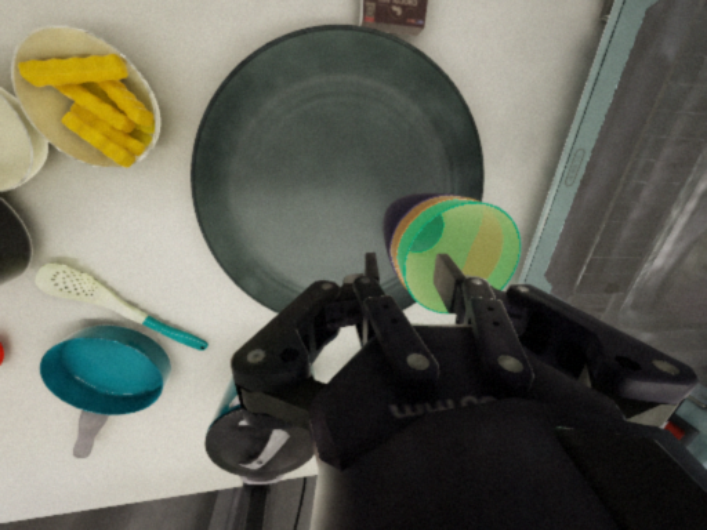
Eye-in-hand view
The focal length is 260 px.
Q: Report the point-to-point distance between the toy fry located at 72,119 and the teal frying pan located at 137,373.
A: 10.7 inches
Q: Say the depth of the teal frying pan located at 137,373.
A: 12.2 inches
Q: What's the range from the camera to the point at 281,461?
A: 10.6 inches
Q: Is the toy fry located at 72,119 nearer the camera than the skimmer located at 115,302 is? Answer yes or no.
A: yes
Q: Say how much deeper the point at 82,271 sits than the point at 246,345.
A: 6.8 inches
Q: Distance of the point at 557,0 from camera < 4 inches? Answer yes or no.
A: no
